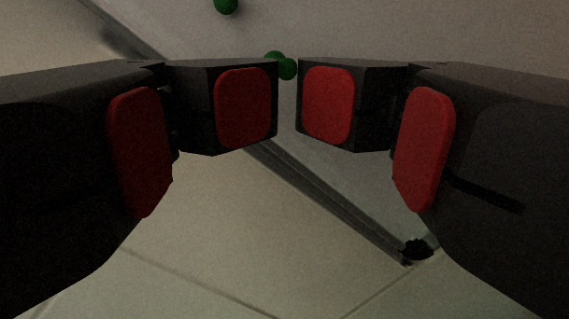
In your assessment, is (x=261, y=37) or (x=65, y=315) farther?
(x=65, y=315)

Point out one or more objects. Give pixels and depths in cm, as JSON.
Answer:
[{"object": "green pin magnet", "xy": [291, 72], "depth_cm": 13.2}]

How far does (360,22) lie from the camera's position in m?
0.18

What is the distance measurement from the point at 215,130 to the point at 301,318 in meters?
0.34

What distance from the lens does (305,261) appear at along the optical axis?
307 millimetres

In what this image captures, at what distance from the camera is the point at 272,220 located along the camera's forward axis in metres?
0.27

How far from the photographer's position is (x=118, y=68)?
0.08 m

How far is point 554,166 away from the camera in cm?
4.9

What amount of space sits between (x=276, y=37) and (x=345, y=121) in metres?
0.10

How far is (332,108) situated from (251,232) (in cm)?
19.6

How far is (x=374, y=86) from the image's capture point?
10.9 cm

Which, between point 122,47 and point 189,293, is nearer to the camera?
point 122,47

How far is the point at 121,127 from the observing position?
2.32 inches

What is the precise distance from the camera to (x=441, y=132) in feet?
0.21

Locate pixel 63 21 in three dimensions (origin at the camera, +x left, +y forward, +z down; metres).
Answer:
(0.154, 0.173, -0.096)

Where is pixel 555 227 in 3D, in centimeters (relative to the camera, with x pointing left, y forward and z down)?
(-4.9, 5.1, 1.2)

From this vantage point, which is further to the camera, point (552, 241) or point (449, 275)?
point (449, 275)

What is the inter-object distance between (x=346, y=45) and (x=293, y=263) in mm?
236
